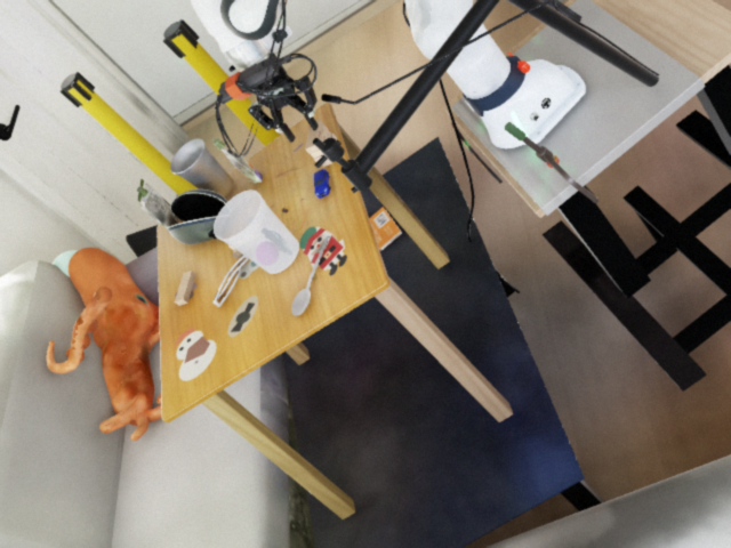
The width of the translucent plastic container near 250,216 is 0.3 ft.
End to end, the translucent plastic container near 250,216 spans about 0.6 ft.
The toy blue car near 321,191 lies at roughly 6.9 ft from the camera.
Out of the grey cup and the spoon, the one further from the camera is the grey cup.
